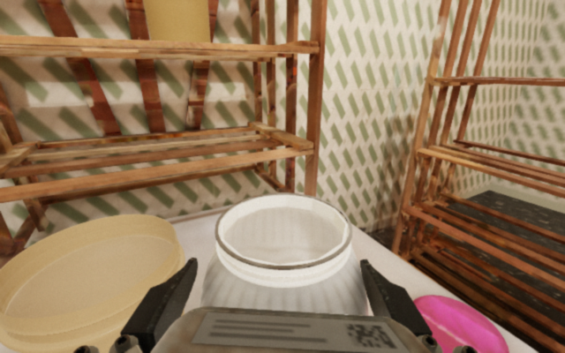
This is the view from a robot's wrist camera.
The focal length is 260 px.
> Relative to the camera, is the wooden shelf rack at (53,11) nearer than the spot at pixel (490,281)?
yep
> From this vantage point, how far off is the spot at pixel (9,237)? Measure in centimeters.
approx. 43.9 cm
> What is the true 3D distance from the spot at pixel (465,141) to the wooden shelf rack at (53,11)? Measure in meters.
approx. 1.228 m
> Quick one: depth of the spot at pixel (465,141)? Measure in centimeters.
approx. 96.4 cm
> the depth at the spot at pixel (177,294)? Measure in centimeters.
approx. 13.1 cm
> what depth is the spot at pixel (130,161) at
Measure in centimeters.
approx. 46.1 cm
